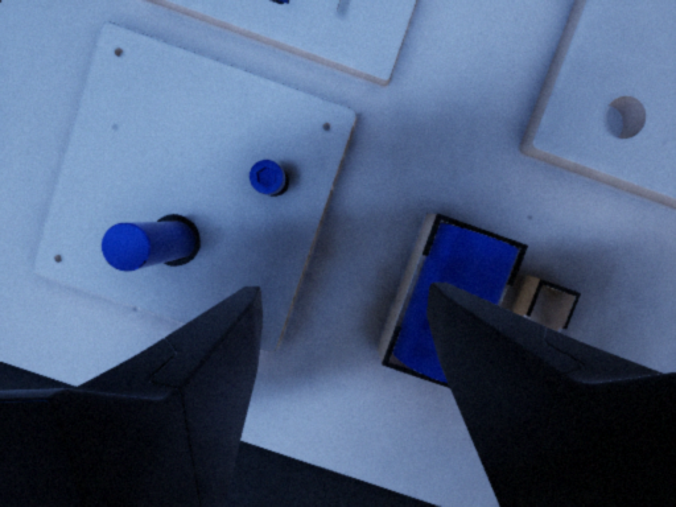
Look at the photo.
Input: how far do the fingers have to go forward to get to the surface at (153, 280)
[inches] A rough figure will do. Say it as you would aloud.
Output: Three inches
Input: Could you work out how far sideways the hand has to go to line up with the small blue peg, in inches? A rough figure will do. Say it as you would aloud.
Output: Left: one inch
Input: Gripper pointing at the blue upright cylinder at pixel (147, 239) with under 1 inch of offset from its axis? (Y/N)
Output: N
